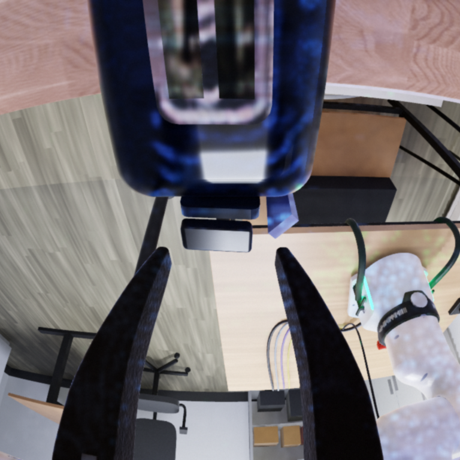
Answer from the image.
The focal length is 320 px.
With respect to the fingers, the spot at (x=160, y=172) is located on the left.
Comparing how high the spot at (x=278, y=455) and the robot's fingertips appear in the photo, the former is lower.
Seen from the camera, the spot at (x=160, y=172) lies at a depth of 13 centimetres.
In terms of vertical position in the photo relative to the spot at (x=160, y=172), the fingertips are further down.
